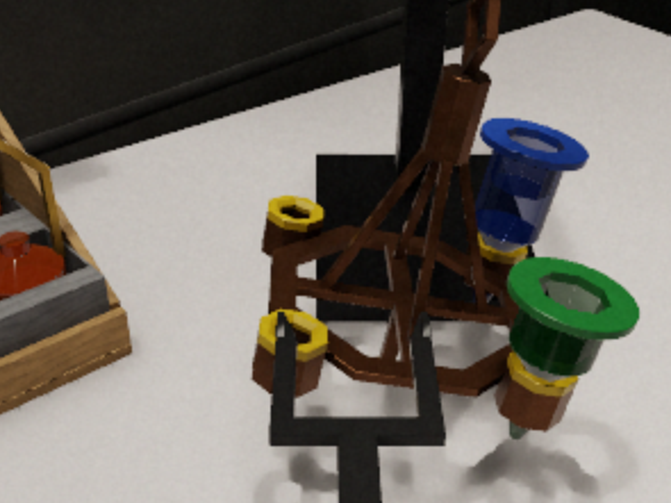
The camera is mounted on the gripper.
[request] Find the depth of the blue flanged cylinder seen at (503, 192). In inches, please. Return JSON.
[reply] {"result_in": 14.6}
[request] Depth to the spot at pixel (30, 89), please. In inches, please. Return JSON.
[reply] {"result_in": 37.2}
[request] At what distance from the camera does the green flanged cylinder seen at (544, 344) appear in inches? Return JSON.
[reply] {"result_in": 11.8}
